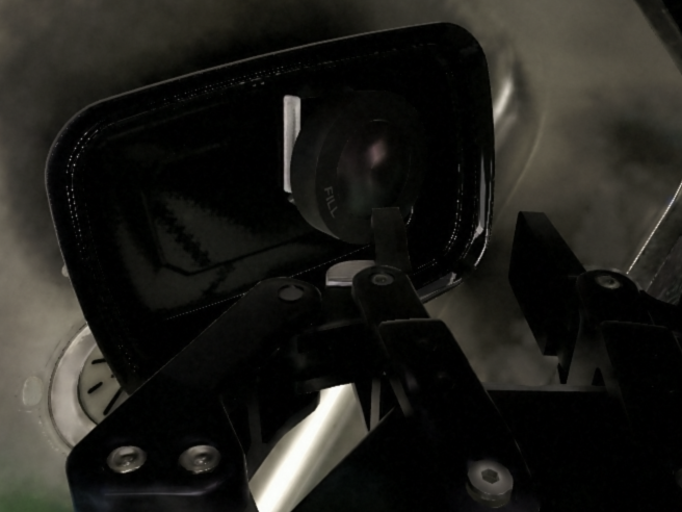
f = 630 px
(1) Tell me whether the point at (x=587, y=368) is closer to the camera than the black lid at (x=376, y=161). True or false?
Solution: True
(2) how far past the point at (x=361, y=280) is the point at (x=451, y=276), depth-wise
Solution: 24.7 cm.
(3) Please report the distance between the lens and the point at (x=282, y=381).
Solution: 12.7 cm or so.
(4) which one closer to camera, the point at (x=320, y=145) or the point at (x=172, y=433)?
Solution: The point at (x=172, y=433) is closest.
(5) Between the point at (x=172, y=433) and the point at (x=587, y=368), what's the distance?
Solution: I get 7.2 cm.
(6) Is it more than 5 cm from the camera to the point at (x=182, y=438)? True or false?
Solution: True
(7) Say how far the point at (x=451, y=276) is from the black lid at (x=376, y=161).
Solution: Estimated: 8.7 cm.
